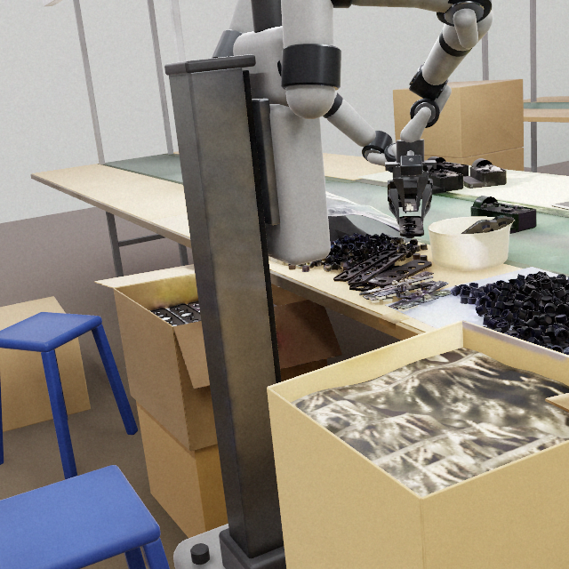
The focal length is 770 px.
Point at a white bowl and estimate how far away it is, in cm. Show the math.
Pixel: (447, 231)
Endpoints: (430, 243), (508, 243)
Size in the image = 508 - 430 = 78 px
Actual size ≈ 16.6 cm
Distance from the camera = focal length * actual size / size in the image = 770 * 16.6 / 78 = 163.9 cm
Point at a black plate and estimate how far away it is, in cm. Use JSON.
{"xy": [367, 277], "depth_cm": 164.3}
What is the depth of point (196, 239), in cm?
138.6
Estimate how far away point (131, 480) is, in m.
2.427
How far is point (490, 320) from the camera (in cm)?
130.1
